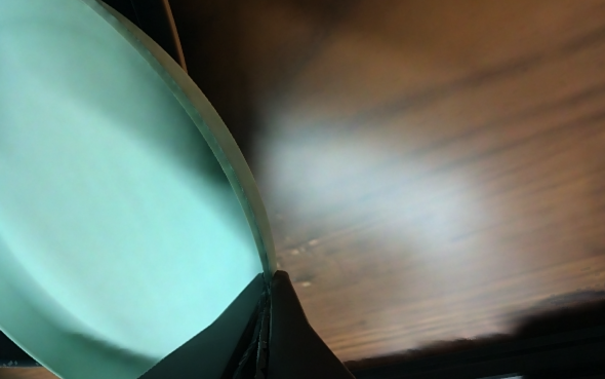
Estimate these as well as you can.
Which sits in front relative to the camera, the spot at pixel (112,73) or the spot at pixel (598,185)?
A: the spot at pixel (112,73)
B: the spot at pixel (598,185)
A
Along the optical axis, what's the offset from the spot at pixel (352,161) to the spot at pixel (344,325)?
A: 1 centimeter
B: 5 centimeters
C: 10 centimeters
D: 3 centimeters
B
What's the as-the-crow-flies distance from the spot at pixel (112,73) to the spot at pixel (575,16)?
A: 9 centimeters
B: 15 centimeters
B
Where along the depth axis is the spot at pixel (575,16), counting from the camera?
A: 7 centimeters
B: 10 centimeters
C: 4 centimeters
B
what depth is the spot at pixel (317,164) at
A: 13 centimeters
B: 19 centimeters
A
